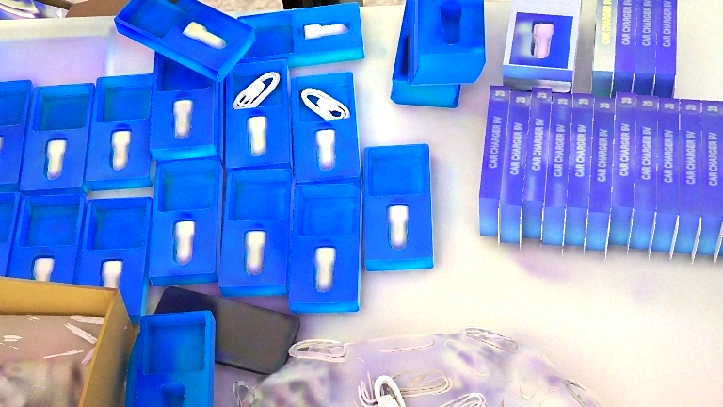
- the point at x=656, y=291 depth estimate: 149 cm
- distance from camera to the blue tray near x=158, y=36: 165 cm
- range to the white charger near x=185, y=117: 162 cm
